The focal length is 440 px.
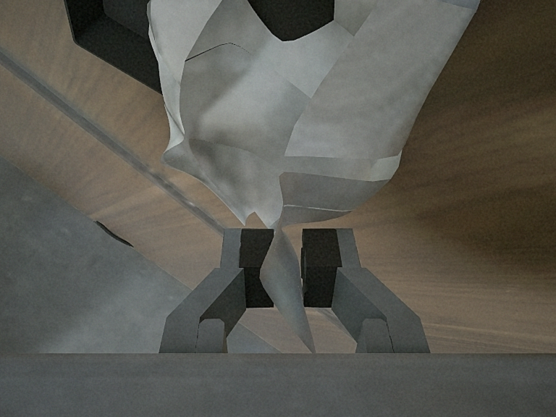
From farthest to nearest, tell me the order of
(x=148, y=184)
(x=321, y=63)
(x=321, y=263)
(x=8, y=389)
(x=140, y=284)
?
(x=140, y=284), (x=148, y=184), (x=321, y=63), (x=321, y=263), (x=8, y=389)

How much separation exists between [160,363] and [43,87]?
24.2 centimetres

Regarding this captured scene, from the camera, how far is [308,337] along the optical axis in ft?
0.383

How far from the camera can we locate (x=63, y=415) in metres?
0.078

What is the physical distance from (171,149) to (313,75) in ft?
0.170

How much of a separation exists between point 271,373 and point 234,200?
0.308ft

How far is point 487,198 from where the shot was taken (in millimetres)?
168

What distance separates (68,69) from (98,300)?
1.052 feet

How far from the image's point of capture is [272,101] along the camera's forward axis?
0.506 feet

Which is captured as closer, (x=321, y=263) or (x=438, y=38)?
(x=438, y=38)

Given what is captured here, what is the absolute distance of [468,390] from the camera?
0.082m

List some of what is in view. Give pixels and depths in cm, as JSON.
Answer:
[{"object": "white tissue", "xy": [368, 64], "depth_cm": 8.7}]

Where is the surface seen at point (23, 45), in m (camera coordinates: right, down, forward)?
(-0.137, -0.088, 0.236)

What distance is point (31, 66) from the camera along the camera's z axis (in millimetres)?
252

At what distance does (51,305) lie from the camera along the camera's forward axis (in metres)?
0.460

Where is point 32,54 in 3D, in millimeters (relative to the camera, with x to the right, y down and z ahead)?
(-134, -84, 240)

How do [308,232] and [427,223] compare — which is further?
[427,223]

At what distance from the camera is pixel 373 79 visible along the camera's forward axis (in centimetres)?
8.7
